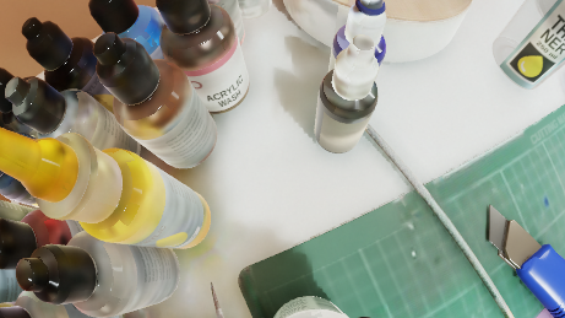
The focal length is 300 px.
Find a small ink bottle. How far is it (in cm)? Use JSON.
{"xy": [353, 81], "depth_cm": 9.6}
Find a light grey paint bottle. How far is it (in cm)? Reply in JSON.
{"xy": [108, 285], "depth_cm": 8.5}
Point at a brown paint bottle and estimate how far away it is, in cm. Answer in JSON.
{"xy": [190, 41], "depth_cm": 10.8}
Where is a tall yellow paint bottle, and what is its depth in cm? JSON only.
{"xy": [137, 195], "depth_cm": 7.8}
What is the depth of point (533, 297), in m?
0.131
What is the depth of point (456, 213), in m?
0.146
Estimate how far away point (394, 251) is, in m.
0.141
